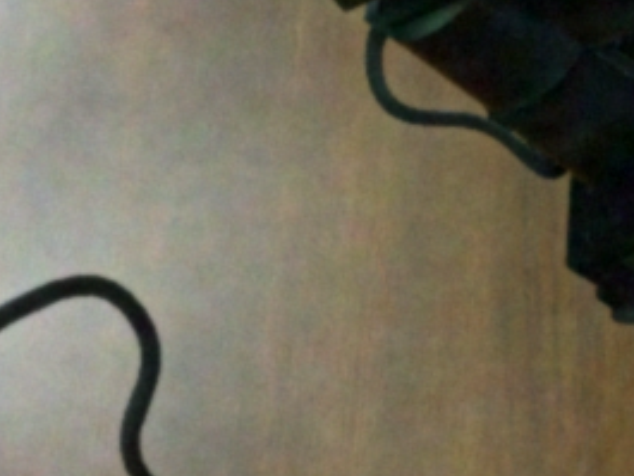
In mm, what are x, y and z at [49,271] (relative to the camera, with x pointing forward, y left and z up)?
(1458, 117, -15)

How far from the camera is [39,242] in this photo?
4.827 ft

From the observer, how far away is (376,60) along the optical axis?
1152 millimetres

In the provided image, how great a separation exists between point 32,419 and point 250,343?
9.9cm

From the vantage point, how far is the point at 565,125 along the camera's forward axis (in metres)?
1.139

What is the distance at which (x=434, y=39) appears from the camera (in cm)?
111.1

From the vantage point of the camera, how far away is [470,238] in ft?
4.787

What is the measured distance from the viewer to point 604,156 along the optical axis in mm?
1151

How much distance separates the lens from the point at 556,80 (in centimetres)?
112.6

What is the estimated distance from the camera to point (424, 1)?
3.659 feet

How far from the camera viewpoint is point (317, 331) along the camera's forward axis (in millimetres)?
1424

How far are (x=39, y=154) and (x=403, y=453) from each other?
9.76 inches

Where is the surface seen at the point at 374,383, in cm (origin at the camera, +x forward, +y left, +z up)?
(140.0, -2.4, -6.1)

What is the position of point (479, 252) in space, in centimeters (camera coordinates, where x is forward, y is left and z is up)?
(145.3, -7.1, -0.6)
